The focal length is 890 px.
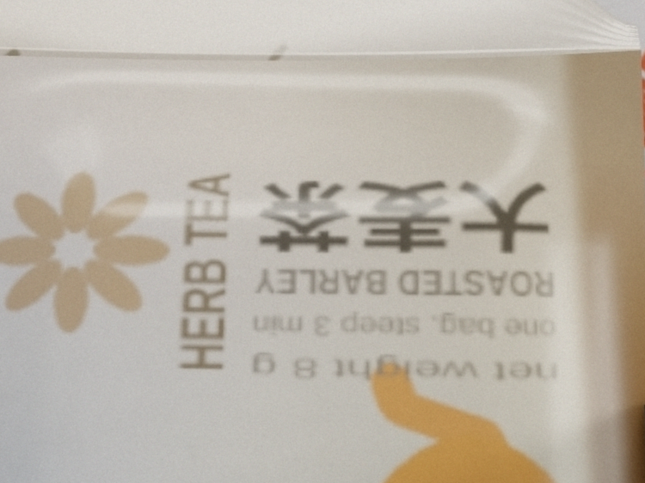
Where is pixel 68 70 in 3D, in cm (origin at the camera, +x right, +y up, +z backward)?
(-3.3, 2.2, -11.3)

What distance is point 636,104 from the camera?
11.0 centimetres

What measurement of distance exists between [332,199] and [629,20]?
0.08 m

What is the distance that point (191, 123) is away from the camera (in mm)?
111

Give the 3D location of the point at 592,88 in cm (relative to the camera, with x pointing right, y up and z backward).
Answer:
(3.3, 1.9, -11.1)

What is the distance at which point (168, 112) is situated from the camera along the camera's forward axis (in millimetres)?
112

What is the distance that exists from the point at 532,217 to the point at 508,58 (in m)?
0.02

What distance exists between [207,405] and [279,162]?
30mm

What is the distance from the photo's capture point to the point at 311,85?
11.4 cm

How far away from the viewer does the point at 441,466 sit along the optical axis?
0.10m

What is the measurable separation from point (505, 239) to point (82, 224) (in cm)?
5.0

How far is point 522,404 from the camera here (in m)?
0.10

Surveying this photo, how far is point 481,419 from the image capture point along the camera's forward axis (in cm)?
10.2

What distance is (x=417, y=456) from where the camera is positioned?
0.10m

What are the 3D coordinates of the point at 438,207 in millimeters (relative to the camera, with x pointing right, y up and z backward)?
(14, 4, -106)

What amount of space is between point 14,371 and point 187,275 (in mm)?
23

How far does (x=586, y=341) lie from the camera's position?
10.5cm

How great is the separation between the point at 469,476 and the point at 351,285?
25 millimetres
